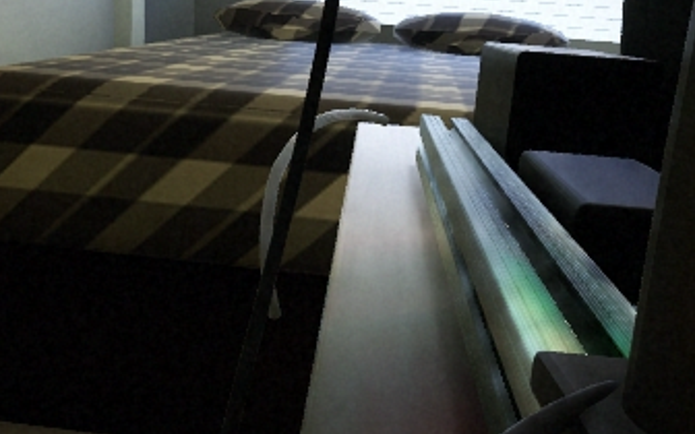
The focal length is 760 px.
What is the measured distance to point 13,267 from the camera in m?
1.354

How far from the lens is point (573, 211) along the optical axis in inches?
11.81

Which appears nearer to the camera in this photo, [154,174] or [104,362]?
[154,174]

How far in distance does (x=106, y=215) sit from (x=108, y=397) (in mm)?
361

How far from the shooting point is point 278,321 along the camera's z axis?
1331mm

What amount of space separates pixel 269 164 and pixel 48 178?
379 millimetres

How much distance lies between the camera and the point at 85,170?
1.258 m

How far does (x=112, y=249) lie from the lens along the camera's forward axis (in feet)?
4.298

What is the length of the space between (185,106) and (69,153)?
0.697ft

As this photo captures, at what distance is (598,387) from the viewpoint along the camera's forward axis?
12.5cm

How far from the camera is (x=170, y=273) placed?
1.327 metres

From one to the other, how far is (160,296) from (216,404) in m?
0.224

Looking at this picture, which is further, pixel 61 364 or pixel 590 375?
pixel 61 364

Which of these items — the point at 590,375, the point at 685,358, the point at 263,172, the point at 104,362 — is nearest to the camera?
the point at 685,358

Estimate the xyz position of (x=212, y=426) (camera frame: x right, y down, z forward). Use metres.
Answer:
(-0.249, 0.383, 1.402)

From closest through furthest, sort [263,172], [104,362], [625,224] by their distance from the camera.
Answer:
[625,224] → [263,172] → [104,362]

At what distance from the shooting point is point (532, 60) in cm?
42.4

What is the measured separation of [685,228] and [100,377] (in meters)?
1.416

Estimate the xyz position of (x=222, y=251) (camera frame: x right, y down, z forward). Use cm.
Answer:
(-21.1, 5.7, 127.8)

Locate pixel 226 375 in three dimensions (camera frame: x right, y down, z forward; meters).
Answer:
(-0.218, 0.283, 1.370)

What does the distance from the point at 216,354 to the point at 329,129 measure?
46.3 cm

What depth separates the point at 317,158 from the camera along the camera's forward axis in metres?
1.214

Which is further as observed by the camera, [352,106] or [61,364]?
[61,364]
